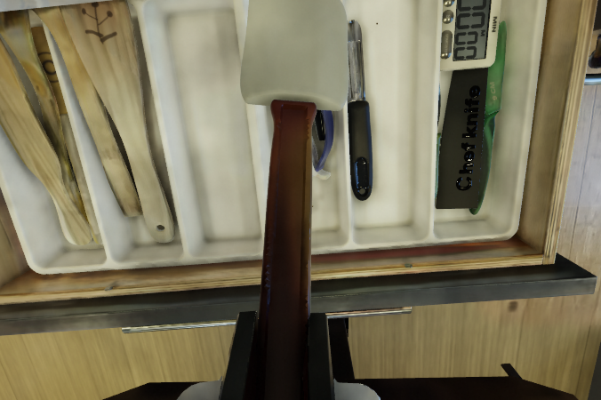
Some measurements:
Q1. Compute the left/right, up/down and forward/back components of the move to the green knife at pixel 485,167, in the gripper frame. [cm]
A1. The gripper should go 22.3 cm right, 1.9 cm down and 28.2 cm forward.

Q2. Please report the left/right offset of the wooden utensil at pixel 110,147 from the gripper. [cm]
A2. 20.3 cm left, roughly.

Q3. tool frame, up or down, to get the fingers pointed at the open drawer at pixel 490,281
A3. The gripper should go down.

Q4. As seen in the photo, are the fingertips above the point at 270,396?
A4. Yes.

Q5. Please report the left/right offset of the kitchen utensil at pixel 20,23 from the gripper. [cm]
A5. 25.5 cm left, roughly.

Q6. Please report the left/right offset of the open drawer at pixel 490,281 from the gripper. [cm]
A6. 19.4 cm right, roughly.

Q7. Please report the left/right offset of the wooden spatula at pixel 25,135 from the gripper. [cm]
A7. 28.9 cm left, roughly.

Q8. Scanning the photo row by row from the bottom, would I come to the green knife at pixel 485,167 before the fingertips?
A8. No.

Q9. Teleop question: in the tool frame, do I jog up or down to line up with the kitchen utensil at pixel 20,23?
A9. Go up.

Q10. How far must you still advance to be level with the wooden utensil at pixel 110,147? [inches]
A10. Something like 10.7 in.

